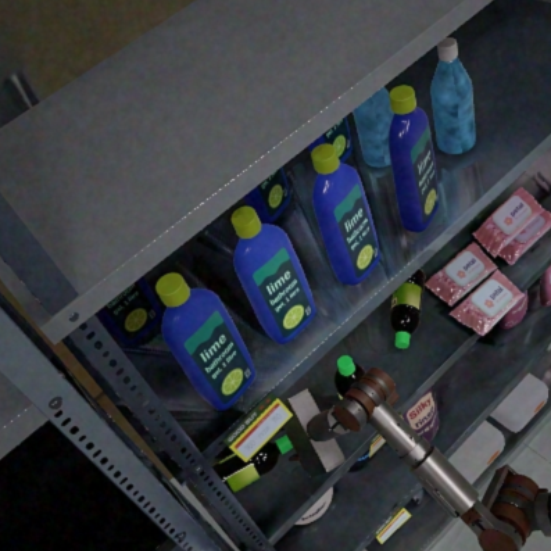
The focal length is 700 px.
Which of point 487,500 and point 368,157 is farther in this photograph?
point 368,157

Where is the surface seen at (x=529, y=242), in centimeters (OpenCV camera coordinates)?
(57.7, -7.5, 156.8)

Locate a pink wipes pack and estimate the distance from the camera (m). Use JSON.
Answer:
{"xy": [493, 303], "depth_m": 1.487}

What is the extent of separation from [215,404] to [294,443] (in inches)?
11.99

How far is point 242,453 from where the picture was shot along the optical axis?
3.544 feet

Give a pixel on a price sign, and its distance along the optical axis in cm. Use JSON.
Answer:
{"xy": [275, 417], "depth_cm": 109.2}

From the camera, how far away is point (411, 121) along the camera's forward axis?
1.033 m

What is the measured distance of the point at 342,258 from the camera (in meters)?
1.092

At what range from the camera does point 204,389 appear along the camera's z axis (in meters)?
1.012

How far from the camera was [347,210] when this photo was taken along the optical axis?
1037 millimetres

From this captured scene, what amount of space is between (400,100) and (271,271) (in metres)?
0.312

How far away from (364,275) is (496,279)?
51.4 centimetres

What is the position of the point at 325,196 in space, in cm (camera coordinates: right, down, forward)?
(7.2, -11.4, 99.9)

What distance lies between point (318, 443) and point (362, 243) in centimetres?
37.9

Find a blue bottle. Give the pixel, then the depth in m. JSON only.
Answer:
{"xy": [267, 278], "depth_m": 0.998}

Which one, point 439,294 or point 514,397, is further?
point 514,397

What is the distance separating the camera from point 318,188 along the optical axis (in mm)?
1002

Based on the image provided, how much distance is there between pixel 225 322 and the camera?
979 mm

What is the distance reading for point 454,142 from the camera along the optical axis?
1260 millimetres

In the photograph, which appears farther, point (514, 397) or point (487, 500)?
point (514, 397)
